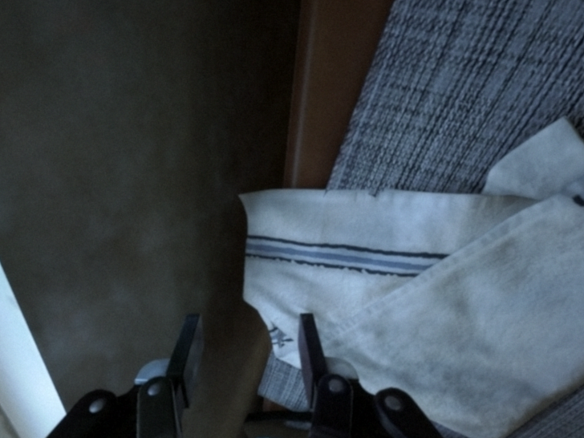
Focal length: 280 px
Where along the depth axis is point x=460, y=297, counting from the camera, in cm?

approx. 16.7 cm

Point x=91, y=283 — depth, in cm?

approx. 12.9 cm

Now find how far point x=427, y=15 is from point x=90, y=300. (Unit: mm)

approx. 204 mm

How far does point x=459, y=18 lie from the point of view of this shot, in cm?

approx. 13.0 cm

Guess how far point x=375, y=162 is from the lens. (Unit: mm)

approx. 155 mm

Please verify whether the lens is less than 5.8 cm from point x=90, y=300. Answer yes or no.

no

